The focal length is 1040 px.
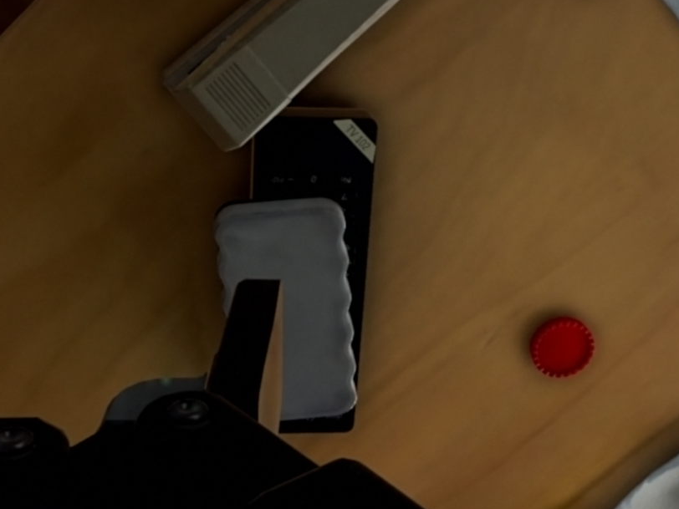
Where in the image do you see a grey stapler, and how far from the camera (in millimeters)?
(293,13), 404 millimeters

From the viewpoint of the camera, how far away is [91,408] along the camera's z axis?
521mm

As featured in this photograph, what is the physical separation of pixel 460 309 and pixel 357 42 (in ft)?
0.478

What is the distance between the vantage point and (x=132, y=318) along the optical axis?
0.504 meters

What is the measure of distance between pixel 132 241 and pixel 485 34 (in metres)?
0.190

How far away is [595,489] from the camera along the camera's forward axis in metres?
0.572

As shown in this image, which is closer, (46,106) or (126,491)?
(126,491)

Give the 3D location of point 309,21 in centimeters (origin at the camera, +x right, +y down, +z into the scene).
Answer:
(-1.2, -9.2, 40.6)

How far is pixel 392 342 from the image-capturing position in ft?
1.718

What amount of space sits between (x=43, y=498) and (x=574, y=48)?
1.350ft

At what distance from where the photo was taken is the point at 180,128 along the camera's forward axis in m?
0.469

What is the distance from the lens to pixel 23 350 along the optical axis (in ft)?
1.656

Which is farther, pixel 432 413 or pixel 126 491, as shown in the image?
pixel 432 413

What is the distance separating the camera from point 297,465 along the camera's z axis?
106 millimetres

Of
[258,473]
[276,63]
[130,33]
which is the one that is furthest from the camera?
[130,33]

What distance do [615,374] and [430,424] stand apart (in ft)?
0.329

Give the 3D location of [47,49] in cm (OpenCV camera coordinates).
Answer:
(-12.8, -9.0, 44.9)

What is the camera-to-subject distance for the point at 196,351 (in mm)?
514
